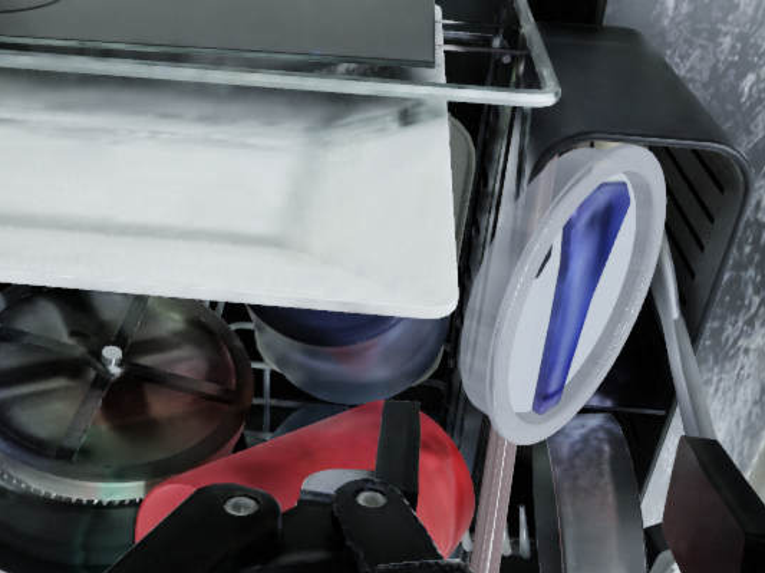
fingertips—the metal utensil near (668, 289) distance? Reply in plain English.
The distance from the fingertips to the metal utensil near (668, 289) is 4.7 inches.
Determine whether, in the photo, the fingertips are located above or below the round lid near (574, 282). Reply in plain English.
In the photo, the fingertips are below the round lid near (574, 282).
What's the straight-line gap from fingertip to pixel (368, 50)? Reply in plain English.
Pixel (368, 50) lies roughly 4.6 inches from the fingertips.
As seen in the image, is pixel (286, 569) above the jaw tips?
No.
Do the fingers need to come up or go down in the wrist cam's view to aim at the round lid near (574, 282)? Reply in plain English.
In the wrist camera frame, the gripper points at the round lid near (574, 282) by going up.
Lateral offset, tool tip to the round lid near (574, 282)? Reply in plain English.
Taken left-right from the claw, the round lid near (574, 282) is located 0.7 inches to the right.
